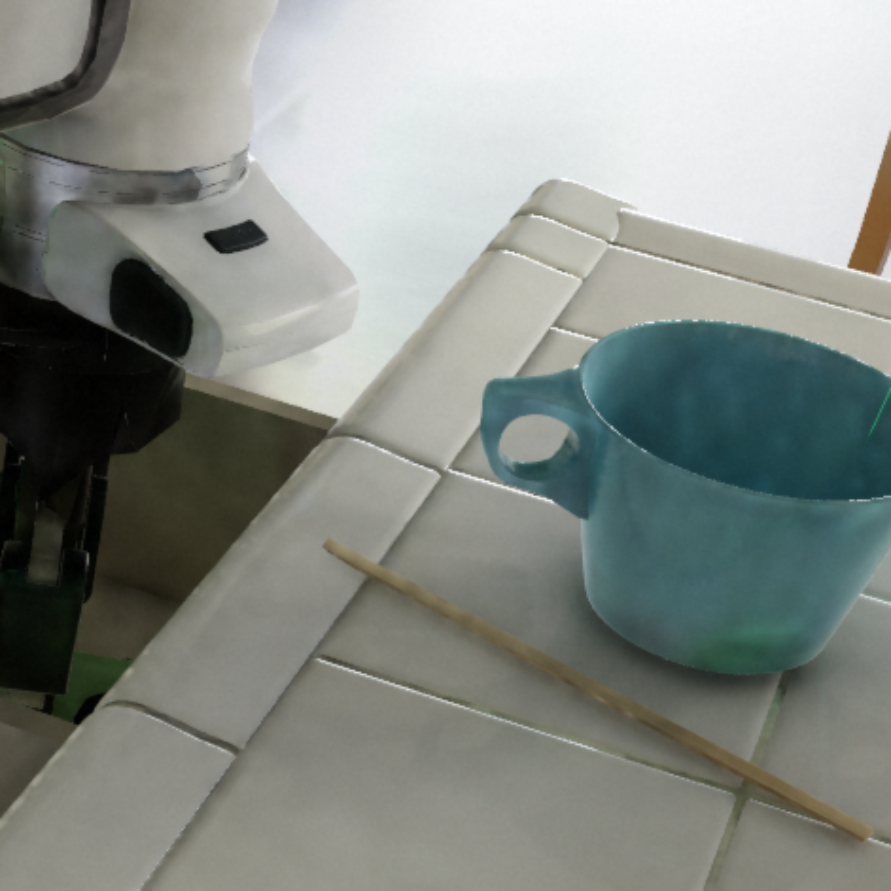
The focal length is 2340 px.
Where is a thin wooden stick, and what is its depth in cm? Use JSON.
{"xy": [833, 816], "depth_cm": 56.3}
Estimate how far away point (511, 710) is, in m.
0.589
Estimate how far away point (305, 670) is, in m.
0.593
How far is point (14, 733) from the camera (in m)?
0.701
